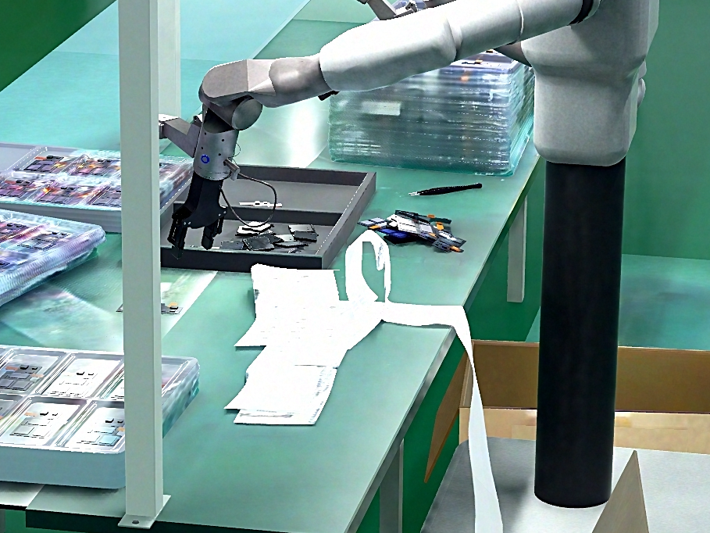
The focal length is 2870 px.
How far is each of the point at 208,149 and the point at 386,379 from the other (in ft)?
1.548

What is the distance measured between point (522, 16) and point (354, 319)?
1.709 ft

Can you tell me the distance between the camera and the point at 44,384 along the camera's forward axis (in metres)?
3.925

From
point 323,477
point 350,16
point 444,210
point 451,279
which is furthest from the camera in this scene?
point 350,16

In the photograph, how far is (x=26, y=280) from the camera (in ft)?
14.439

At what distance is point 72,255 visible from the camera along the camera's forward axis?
4511mm

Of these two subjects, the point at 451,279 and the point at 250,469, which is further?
the point at 451,279

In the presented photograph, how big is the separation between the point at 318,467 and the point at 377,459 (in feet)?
0.277

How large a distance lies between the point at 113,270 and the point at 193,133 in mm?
334

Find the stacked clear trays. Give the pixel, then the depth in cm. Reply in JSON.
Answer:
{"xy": [428, 93], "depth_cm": 505.8}

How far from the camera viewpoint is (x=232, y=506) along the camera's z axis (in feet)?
11.965

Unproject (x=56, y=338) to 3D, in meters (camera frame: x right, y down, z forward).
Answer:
(-0.440, 0.105, 4.245)

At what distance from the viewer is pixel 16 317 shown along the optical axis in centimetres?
432.9

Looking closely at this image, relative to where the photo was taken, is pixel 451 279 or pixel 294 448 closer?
pixel 294 448

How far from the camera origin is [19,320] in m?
4.316

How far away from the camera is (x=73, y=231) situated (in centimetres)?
459.2

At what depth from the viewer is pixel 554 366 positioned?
15.455ft

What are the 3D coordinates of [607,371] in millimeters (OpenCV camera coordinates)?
(414, 172, 4717)

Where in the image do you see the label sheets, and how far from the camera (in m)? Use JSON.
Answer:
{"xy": [315, 406], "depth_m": 3.980}
